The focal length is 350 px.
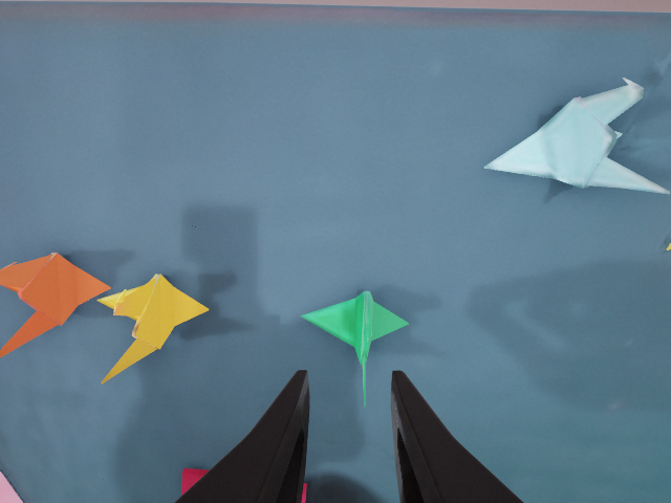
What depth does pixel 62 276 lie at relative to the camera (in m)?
0.176

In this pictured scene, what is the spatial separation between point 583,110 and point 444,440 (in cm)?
14.2

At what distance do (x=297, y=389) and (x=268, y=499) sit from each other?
3.0 cm

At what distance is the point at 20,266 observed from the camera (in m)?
0.155

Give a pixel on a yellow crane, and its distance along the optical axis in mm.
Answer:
(153, 311), 167 mm

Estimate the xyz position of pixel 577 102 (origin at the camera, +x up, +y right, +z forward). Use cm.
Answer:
(6.1, 9.8, 14.4)

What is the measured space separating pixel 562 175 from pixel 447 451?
139 millimetres

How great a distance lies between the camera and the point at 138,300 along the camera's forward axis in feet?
0.512

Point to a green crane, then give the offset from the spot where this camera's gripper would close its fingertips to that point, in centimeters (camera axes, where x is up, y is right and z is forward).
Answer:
(359, 312), offset (1.1, 0.7, 6.5)

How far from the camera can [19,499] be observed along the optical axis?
0.690 feet

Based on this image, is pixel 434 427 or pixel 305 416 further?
pixel 305 416

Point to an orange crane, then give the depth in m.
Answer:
(43,285), 0.166 m

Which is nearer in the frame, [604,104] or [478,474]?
[478,474]

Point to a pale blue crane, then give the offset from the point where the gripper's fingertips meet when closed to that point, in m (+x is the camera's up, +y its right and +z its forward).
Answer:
(564, 151), offset (0.083, 0.094, 0.046)

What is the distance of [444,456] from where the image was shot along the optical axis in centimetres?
6.4

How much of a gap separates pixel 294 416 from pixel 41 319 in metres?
0.155

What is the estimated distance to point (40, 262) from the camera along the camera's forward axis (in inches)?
6.48

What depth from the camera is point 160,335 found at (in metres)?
0.175

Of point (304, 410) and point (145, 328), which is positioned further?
point (145, 328)

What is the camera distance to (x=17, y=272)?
153mm

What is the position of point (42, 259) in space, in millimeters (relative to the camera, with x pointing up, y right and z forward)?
(-4, -137, 166)
